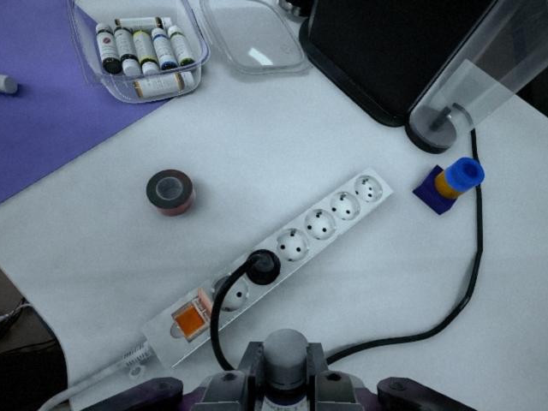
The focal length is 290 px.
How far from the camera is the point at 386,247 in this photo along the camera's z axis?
37.8cm

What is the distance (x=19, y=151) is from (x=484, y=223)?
2.069 ft

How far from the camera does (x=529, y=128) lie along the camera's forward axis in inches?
19.49

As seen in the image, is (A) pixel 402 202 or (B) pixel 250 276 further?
(A) pixel 402 202

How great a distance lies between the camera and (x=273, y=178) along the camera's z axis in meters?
0.400

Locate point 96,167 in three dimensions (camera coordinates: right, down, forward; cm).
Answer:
(-22.1, -4.8, 37.9)

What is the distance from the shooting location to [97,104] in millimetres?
412

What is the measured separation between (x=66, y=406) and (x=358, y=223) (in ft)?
1.386

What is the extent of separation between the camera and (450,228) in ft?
1.310

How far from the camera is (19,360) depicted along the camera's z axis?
60.8 centimetres

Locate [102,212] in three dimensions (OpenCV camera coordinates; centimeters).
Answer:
(-20.2, 0.9, 35.7)

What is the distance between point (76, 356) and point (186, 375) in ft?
0.355

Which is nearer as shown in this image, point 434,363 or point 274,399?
point 274,399

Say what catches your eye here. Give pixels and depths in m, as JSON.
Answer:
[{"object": "blue cylinder", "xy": [465, 168], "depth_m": 0.361}, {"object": "white vial", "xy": [161, 39], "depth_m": 0.436}, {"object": "black cable", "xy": [480, 226], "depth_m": 0.397}, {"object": "clear container", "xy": [504, 38], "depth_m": 0.282}, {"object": "white power strip", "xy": [177, 340], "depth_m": 0.277}]

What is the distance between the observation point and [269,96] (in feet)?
1.491

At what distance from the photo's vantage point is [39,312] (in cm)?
31.2

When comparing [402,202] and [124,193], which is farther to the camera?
[402,202]
